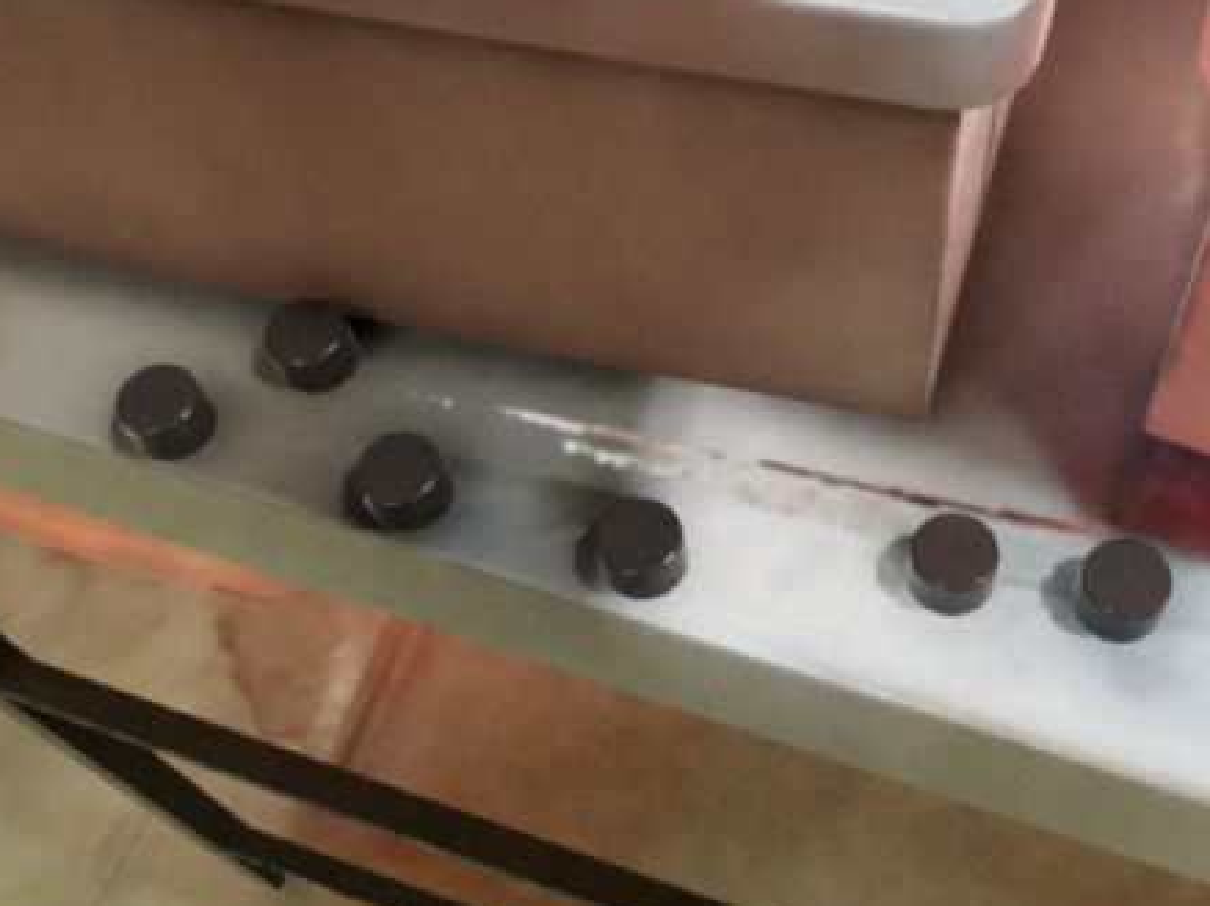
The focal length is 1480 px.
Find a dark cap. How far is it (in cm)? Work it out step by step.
Location: (948, 553)
Opposite edges: (943, 615), (960, 514)
Size in pixels = √((960 - 943)² + (615 - 514)²) = 102 px
True size ≈ 1.9 cm
Depth = focal length × true size / size in pixels = 1480 × 1.9 / 102 = 27.6 cm
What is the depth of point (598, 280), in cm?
28.2
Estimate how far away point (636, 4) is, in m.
0.203
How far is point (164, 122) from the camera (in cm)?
27.3
